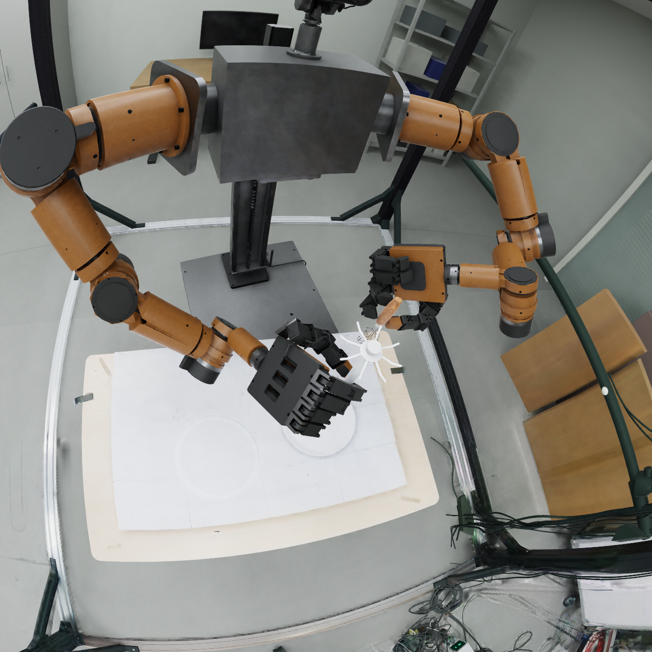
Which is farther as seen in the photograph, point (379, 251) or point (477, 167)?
point (477, 167)

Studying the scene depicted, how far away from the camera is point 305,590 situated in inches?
42.37

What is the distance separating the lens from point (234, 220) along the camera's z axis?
1.030 m

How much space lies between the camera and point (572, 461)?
4.483ft

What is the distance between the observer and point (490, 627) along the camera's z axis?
3.444ft

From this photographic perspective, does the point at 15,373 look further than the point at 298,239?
No

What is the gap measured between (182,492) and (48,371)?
1.230 m

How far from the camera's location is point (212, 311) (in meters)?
1.216

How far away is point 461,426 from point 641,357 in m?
1.213

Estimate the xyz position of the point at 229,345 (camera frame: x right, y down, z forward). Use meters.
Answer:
(-0.204, 0.040, 0.668)

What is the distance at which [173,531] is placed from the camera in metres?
0.641

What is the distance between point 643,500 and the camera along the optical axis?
544mm

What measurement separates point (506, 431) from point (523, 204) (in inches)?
59.80

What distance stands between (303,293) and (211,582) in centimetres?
131.7

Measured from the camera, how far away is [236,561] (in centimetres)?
108.3

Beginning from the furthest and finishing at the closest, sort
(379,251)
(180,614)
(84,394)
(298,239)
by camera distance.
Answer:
(298,239)
(180,614)
(84,394)
(379,251)

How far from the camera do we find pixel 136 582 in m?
0.908

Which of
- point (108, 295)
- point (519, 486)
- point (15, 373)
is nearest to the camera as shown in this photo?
point (108, 295)

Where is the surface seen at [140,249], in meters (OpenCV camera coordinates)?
(-1.144, -0.469, 1.751)

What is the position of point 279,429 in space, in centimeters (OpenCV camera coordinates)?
(-12.2, 27.5, 83.1)

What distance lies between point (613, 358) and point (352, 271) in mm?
1631

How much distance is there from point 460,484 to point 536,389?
2.601 feet

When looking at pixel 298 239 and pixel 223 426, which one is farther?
pixel 298 239
